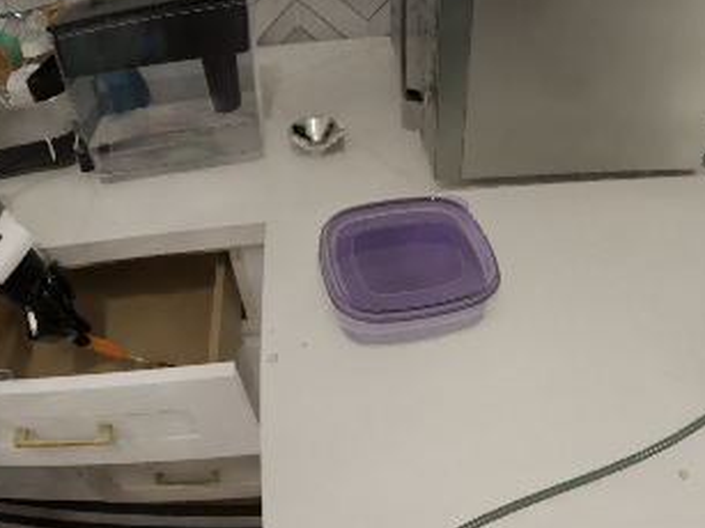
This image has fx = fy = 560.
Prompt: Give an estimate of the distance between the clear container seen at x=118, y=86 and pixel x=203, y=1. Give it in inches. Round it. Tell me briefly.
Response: 6 in or so.

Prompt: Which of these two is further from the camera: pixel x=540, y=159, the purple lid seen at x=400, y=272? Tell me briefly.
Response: Pixel x=540, y=159, it's more distant.

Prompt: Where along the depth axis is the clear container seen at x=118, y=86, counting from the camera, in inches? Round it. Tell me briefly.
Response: Close to 27 in.

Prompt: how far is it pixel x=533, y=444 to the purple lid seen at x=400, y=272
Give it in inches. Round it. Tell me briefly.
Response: Close to 8 in.

